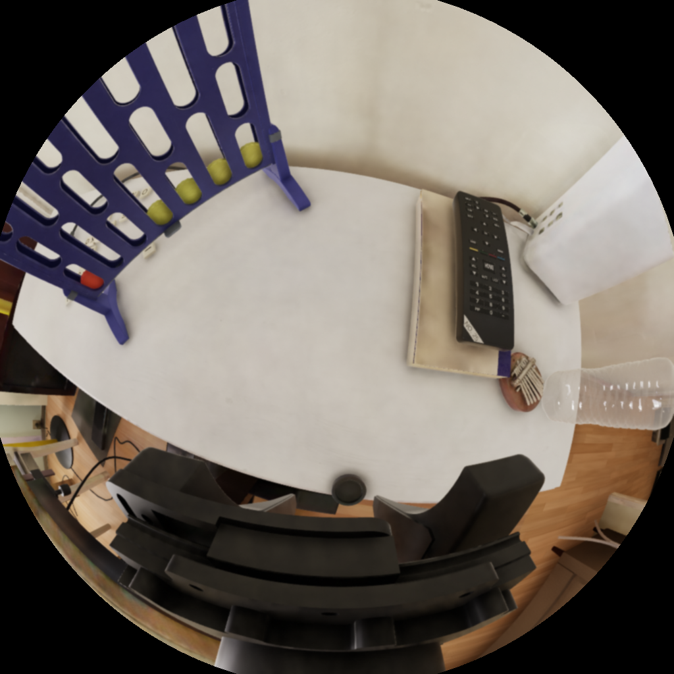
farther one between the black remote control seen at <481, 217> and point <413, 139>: point <413, 139>
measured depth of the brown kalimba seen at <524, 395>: 19.0 cm
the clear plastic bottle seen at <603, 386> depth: 12.2 cm
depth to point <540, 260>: 20.7 cm
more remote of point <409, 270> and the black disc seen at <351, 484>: point <409, 270>
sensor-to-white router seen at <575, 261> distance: 16.5 cm
